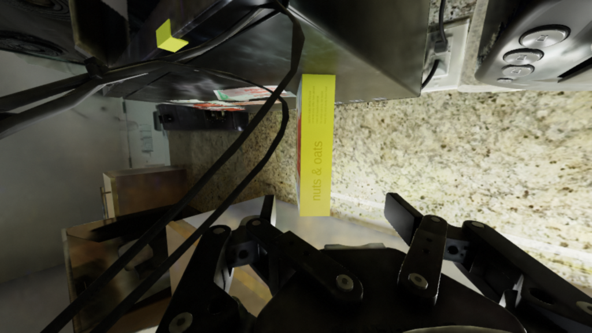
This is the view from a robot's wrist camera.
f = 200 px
in-plane offset from the gripper's centerline to the packet at (244, 89) (inches) = 3.8 left / 3.7 up
the point at (271, 55) lateral position vs fingertips (inches) = 1.8 left
sideways alignment to the point at (148, 3) (inches) = 5.6 left
